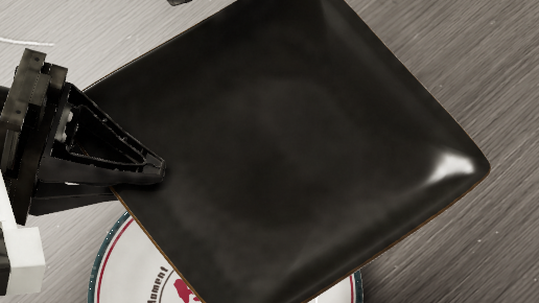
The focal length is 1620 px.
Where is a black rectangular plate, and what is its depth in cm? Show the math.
Pixel: (298, 133)
Edge pixels: (143, 231), (400, 60)
Size in the image = sqrt((400 - 143)^2 + (231 - 60)^2) = 309 px
True size: about 20.5 cm
Depth = focal length * true size / size in the image = 1620 * 20.5 / 309 = 107.5 cm
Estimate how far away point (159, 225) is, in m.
0.990
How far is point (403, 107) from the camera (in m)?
1.047
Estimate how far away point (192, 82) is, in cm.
105.2
